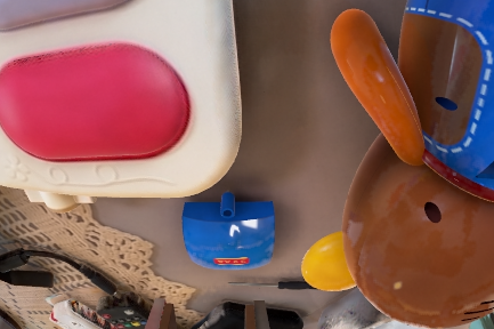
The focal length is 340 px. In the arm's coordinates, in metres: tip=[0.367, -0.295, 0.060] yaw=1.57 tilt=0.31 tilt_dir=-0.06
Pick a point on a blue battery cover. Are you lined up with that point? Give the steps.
Blue battery cover: pixel (245, 235)
Where the gripper would land: (220, 177)
Error right in the image ≈ 0.014 m
Error up in the image ≈ -0.022 m
Image right, in the arm's axes = (cos(yaw), sin(yaw)) = (cos(1.57), sin(1.57)) = (0.001, 1.000)
Image up, in the arm's axes = (-sin(yaw), cos(yaw)) = (-1.000, 0.001)
Move = error right × image right + error up × image up = 0.014 × (0.001, 1.000) + (-0.022) × (-1.000, 0.001) = (0.022, 0.014) m
New position = tip + move = (0.367, -0.295) + (0.022, 0.014) = (0.389, -0.281) m
Distance to move = √(0.022² + 0.014²) = 0.026 m
Lined up (within 0.02 m)? 0.026 ≥ 0.02, so no
